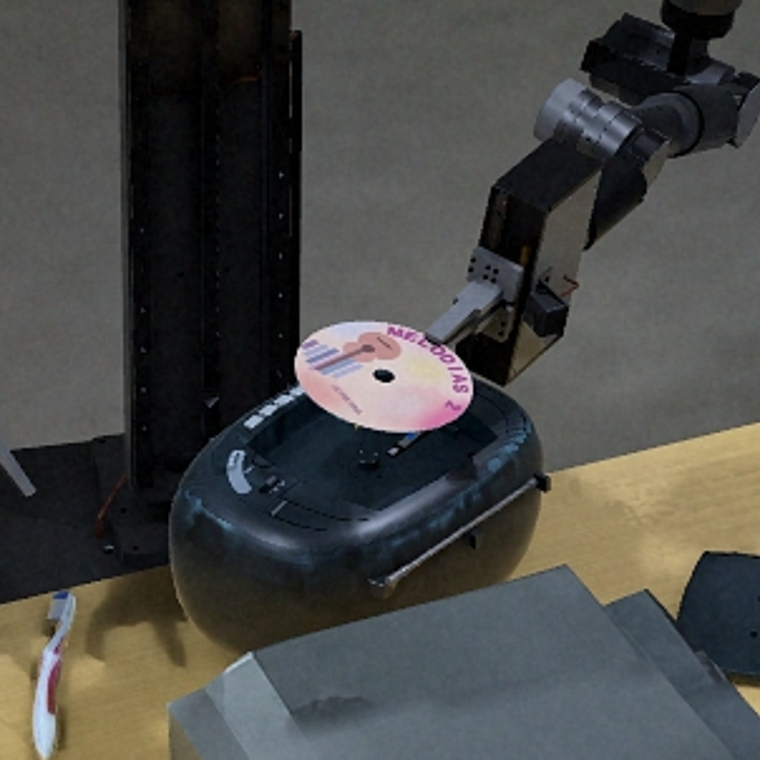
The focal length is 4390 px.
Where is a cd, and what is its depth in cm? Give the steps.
Location: (436, 403)
Edges: (297, 377), (469, 377)
Span in pixels = 469 - 297 = 172 px
True span ≈ 11.9 cm
Depth = focal length * true span / span in pixels = 4390 * 11.9 / 172 = 303.7 cm
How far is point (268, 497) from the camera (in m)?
3.023
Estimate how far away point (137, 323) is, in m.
3.747
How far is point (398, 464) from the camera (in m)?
3.099
